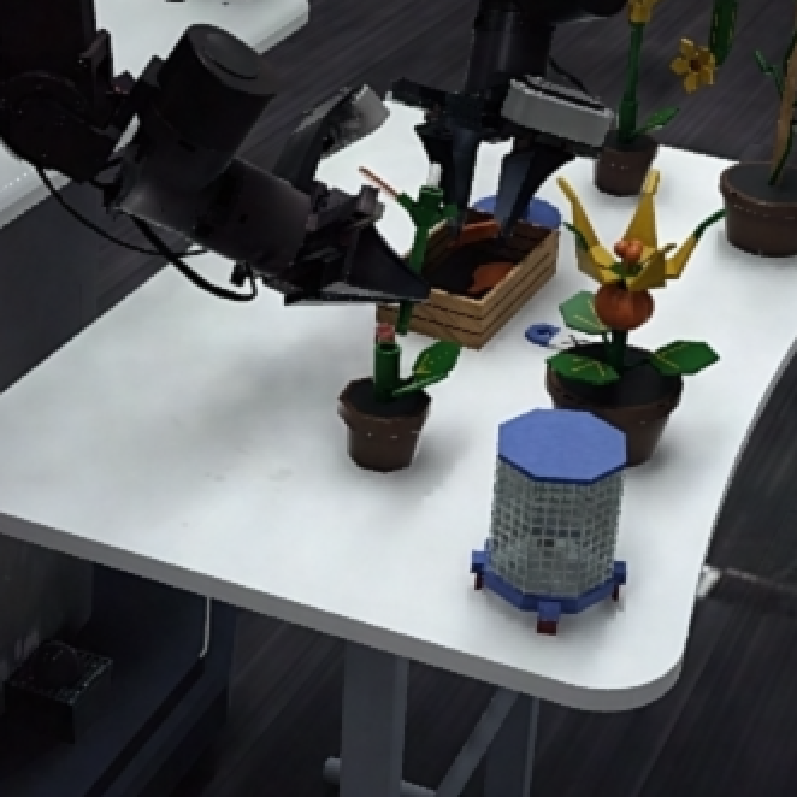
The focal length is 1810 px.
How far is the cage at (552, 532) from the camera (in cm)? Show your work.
True size ≈ 12.1 cm
Opposite edges: (540, 632), (568, 409)
Apparent size = sqrt((568 - 540)^2 + (632 - 409)^2) = 225 px
Distance from the camera = focal length * true size / apparent size = 1810 * 12.1 / 225 = 97.3 cm
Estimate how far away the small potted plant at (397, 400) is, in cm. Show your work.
True size ≈ 5.6 cm
Opposite edges: (350, 380), (430, 415)
Apparent size = sqrt((430 - 350)^2 + (415 - 380)^2) = 87 px
Distance from the camera = focal length * true size / apparent size = 1810 * 5.6 / 87 = 116.5 cm
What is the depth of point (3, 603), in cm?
160.7
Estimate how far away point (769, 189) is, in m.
1.389
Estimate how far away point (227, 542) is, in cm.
102.3
